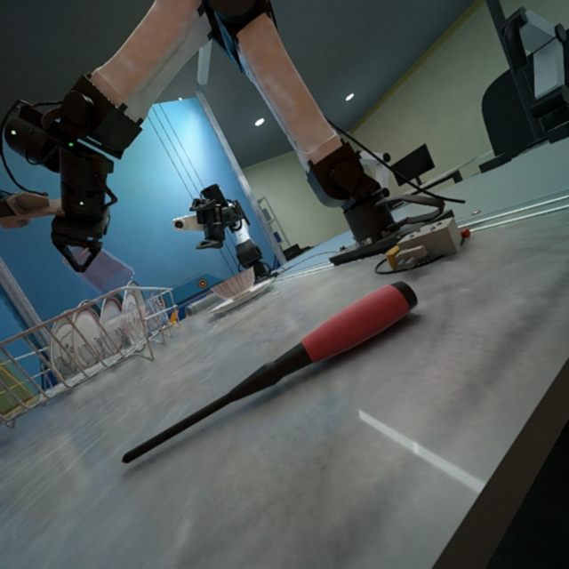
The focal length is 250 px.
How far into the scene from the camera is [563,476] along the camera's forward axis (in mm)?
108

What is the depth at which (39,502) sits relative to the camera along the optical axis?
0.422 ft

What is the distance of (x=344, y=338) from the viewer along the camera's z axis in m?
0.116

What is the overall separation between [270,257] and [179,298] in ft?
1.623

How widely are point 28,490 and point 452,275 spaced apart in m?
0.290

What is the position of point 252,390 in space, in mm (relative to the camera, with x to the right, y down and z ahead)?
(-15, 51, 118)

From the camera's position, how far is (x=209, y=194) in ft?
2.426

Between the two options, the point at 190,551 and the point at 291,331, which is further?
the point at 291,331

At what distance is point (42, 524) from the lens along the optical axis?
0.109m

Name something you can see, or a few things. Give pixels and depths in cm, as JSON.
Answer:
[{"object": "striped bowl", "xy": [244, 278], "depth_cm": 53.6}, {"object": "white dish rack", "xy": [62, 316], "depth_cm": 31.5}, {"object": "grey yellow gadget", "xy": [402, 256], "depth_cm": 18.7}]

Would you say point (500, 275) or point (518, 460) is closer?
point (518, 460)

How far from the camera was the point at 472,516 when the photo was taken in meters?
0.046

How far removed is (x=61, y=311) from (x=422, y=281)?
49.16 inches

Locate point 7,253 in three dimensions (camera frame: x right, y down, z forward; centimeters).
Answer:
(-102.3, -11.3, 90.8)

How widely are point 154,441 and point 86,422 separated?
7.10 inches

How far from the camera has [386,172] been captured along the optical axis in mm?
1211

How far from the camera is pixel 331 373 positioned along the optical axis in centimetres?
11.2

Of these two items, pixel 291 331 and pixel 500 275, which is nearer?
pixel 500 275
